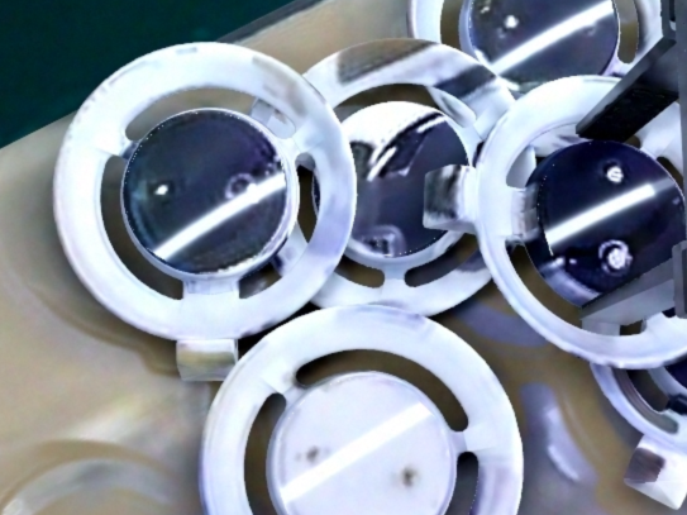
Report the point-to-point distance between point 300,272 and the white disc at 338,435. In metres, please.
0.081 m
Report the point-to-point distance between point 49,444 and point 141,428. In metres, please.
0.041 m
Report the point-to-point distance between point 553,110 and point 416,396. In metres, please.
0.143 m
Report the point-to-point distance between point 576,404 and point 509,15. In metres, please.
0.194 m
